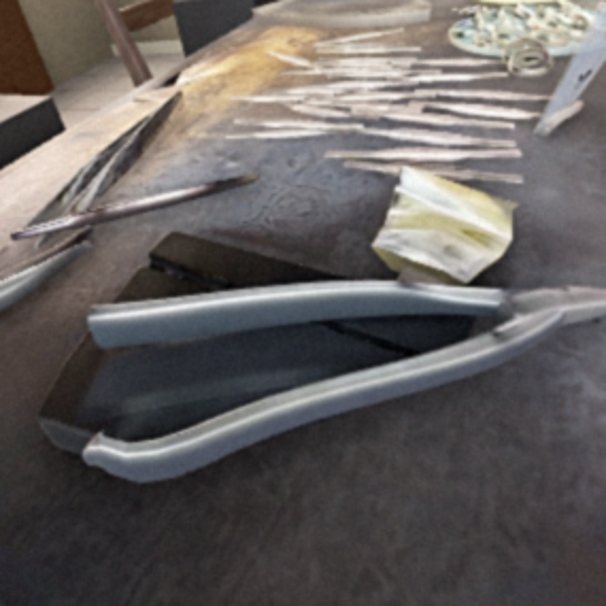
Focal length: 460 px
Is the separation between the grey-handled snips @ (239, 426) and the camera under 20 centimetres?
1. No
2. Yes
2
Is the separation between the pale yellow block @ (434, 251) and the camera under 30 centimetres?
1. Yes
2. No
1
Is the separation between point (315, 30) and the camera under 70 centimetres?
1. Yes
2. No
1
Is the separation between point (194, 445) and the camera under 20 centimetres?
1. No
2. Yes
2
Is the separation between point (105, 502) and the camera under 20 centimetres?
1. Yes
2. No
1
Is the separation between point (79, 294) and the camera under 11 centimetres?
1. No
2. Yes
1
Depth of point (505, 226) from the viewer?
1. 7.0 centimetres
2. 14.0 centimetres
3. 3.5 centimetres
2
